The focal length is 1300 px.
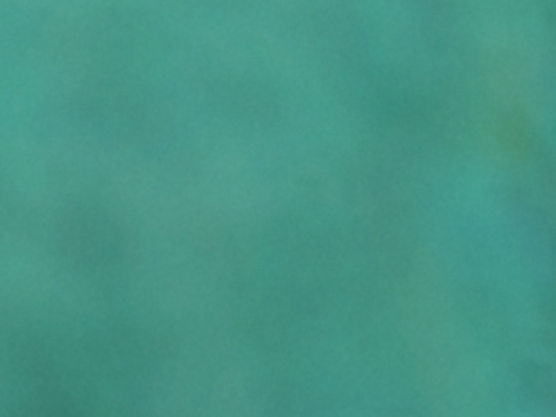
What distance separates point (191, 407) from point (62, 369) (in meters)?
0.011

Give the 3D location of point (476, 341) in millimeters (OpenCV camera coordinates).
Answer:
(17, 11, 110)

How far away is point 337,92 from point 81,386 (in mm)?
35

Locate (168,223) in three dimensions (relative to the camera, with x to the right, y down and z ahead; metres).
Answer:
(-0.009, 0.001, 0.111)

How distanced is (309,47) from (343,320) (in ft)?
0.083

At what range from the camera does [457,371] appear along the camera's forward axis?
0.109 metres

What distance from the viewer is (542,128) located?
11.7cm

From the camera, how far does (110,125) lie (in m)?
0.114

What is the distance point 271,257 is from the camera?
111 mm

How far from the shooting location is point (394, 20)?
0.391 feet

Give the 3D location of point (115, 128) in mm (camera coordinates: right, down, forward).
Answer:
(-14, -7, 114)

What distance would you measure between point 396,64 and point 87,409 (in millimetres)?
41

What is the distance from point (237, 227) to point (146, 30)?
0.020 meters

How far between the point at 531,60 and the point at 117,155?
1.50 inches

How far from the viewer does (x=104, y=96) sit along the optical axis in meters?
0.115

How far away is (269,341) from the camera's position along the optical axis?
0.109m

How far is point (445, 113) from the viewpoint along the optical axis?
4.60 inches

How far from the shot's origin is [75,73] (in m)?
0.115
